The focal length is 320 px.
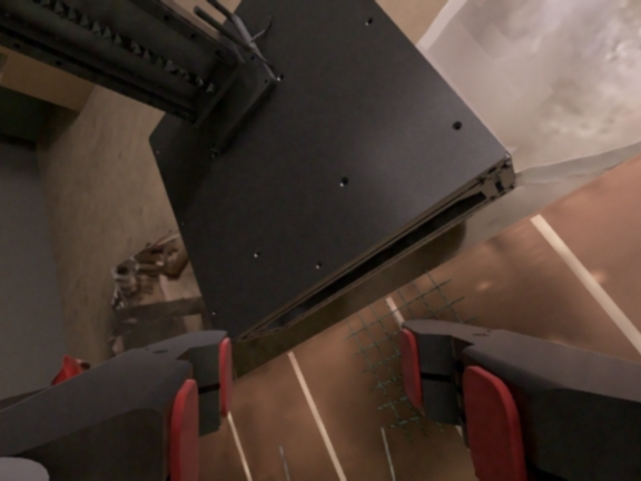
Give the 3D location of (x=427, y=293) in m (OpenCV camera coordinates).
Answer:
(0.064, 0.032, 0.201)

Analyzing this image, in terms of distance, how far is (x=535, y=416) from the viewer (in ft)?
0.25

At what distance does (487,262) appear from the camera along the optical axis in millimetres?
185

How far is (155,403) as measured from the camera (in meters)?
0.07

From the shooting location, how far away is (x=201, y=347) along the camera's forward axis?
0.14 m

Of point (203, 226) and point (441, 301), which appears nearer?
point (441, 301)

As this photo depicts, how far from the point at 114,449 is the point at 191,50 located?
0.55 m

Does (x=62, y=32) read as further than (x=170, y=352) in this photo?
Yes

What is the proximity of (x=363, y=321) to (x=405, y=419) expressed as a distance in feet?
0.21

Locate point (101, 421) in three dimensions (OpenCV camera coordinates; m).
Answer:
(-0.043, 0.035, 0.060)

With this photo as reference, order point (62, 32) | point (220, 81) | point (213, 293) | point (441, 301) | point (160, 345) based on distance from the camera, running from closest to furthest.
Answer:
point (160, 345), point (441, 301), point (62, 32), point (220, 81), point (213, 293)

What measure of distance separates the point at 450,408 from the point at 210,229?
52.3 centimetres

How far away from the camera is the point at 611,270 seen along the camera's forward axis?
159 mm

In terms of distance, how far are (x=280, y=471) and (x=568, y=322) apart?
8.88 inches

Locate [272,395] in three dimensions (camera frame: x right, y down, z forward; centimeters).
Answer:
(-4.1, 12.7, 26.1)

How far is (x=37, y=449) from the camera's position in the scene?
0.166ft

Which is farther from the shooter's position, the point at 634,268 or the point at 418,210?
the point at 418,210

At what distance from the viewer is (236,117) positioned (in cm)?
54.3

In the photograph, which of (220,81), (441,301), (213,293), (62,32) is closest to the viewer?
(441,301)

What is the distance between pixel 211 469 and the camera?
0.965 feet

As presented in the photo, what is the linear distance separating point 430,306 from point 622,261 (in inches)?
3.49

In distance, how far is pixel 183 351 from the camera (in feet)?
0.40
